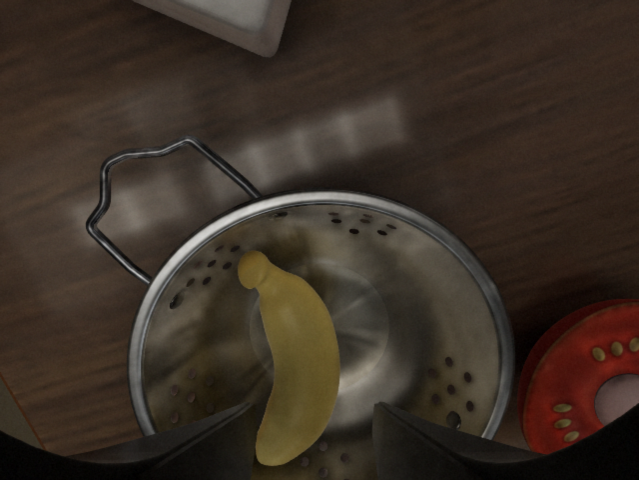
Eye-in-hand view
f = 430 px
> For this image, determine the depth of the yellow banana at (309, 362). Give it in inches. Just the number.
4.8
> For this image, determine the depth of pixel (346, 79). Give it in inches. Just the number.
5.0
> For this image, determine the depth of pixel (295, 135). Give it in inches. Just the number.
5.1
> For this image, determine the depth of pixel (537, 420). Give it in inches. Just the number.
5.0
